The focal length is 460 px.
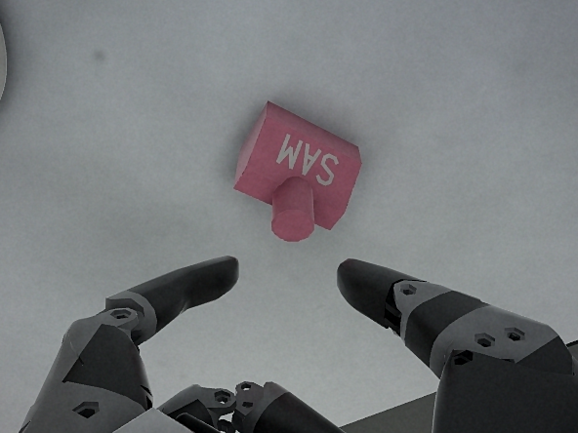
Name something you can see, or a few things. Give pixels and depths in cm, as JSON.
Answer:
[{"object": "pink name block", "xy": [279, 145], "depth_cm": 15.8}]

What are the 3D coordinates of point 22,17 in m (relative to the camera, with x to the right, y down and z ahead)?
(-0.086, -0.064, 0.148)

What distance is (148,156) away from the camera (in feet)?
0.60

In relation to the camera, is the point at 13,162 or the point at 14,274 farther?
the point at 14,274

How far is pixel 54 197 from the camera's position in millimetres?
196

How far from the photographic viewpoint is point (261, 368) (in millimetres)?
281

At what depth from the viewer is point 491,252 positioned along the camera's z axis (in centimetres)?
21.5

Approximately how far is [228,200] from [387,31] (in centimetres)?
9.2

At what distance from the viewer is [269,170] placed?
0.513 ft

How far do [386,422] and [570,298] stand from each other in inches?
60.06

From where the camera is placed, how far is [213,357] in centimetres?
27.4

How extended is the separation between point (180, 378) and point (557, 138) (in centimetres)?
24.6

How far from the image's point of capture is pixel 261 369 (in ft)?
0.93

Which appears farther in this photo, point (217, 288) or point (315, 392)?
point (315, 392)

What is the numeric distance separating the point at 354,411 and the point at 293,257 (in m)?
0.16

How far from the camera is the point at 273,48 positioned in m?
0.15

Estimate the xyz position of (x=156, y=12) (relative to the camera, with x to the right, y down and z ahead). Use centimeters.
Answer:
(-4.2, -6.6, 14.7)

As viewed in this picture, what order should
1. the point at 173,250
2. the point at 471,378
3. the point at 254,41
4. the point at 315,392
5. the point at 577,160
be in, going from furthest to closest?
the point at 315,392 > the point at 173,250 > the point at 577,160 > the point at 254,41 > the point at 471,378
